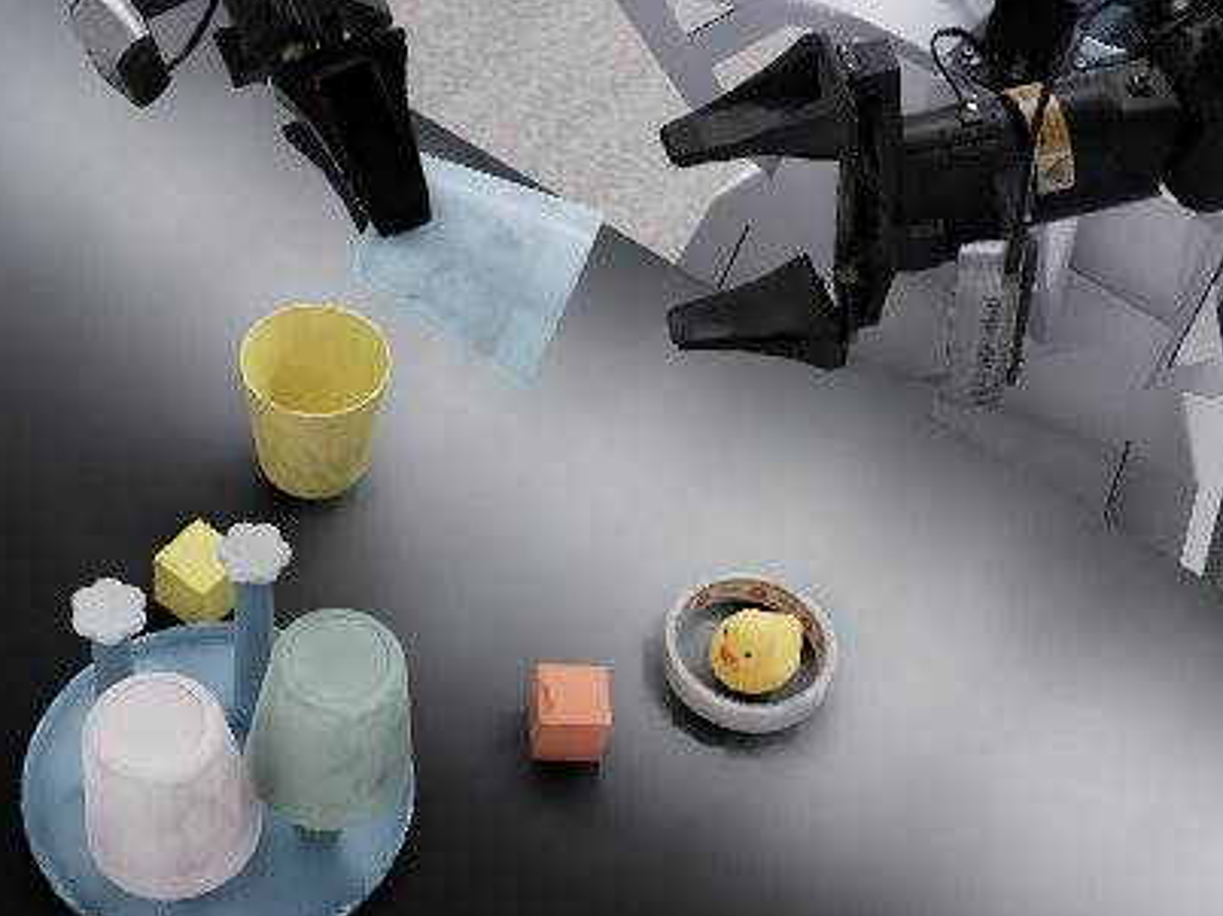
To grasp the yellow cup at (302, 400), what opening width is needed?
67mm
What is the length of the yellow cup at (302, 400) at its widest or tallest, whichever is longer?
100mm
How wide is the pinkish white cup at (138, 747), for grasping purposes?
70mm
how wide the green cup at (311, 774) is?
68mm
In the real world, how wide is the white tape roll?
88mm
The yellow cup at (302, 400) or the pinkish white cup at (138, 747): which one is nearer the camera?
The pinkish white cup
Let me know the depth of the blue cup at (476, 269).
772mm
